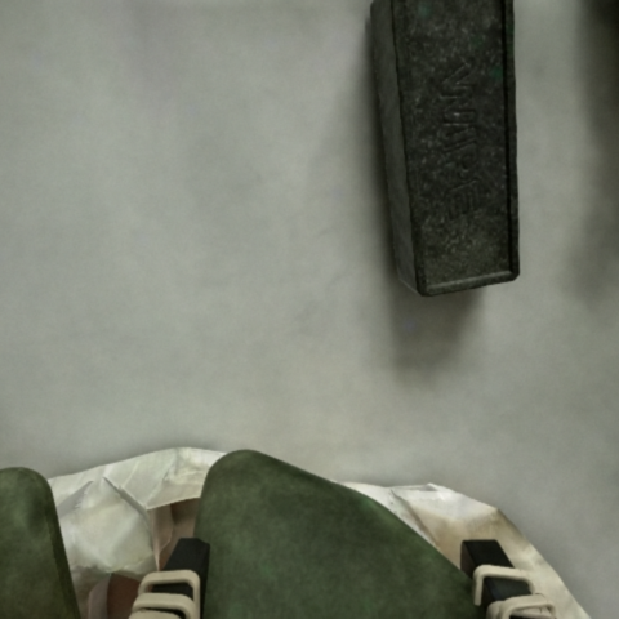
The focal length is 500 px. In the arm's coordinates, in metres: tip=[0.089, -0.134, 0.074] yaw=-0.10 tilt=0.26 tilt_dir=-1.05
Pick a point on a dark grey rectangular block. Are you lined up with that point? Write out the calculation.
Dark grey rectangular block: pixel (454, 127)
Where the gripper would land: (280, 327)
Gap right in the image ≈ 0.071 m
Gap up in the image ≈ 0.093 m
Image right, in the arm's axes = (cos(yaw), sin(yaw)) = (cos(-0.10), sin(-0.10)) = (0.995, -0.100)
Image up, in the arm's axes = (-sin(yaw), cos(yaw)) = (0.100, 0.995)
Move = gap right · image right + gap up · image up = 0.071 · (0.995, -0.100) + 0.093 · (0.100, 0.995) = (0.080, 0.085) m
Target = tip + move = (0.089, -0.134) + (0.080, 0.085) = (0.169, -0.049) m
Length of the move = √(0.080² + 0.085²) = 0.117 m
Lined up (within 0.02 m)? 0.117 ≥ 0.02, so no
